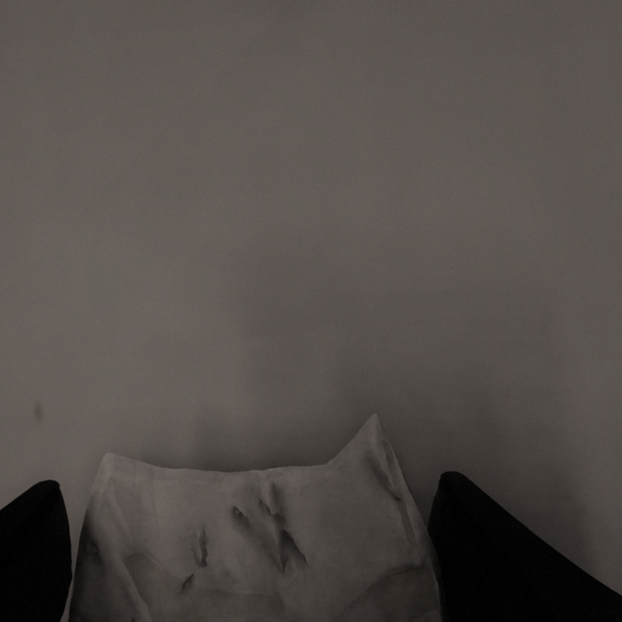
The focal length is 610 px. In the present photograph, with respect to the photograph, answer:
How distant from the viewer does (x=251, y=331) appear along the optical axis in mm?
168

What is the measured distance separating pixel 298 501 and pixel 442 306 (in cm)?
8.3

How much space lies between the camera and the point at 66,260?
0.166 metres

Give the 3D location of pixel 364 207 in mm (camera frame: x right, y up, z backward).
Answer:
(15, 30, -177)

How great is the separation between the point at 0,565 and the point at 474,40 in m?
0.183

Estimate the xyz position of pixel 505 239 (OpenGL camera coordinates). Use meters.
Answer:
(0.057, 0.021, -0.180)

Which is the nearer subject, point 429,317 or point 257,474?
point 257,474

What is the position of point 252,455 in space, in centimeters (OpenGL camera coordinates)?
(-1.6, -3.8, -16.3)

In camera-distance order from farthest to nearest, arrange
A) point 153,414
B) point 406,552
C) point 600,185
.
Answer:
point 600,185
point 153,414
point 406,552

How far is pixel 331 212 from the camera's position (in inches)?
6.91

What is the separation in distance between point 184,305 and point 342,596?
0.090m

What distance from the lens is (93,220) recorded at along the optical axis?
0.168 metres

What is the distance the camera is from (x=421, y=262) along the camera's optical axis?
176 mm

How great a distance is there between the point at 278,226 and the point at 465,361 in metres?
0.065

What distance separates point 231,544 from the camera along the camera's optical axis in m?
0.110

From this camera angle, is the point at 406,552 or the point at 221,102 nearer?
the point at 406,552

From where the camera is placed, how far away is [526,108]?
7.36 inches

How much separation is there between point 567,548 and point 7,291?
0.167 meters

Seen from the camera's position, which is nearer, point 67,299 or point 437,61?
point 67,299

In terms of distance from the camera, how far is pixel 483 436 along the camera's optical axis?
0.559 ft

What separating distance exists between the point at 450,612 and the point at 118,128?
0.146 meters

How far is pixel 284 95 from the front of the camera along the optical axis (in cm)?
17.9

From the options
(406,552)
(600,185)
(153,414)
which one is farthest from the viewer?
(600,185)
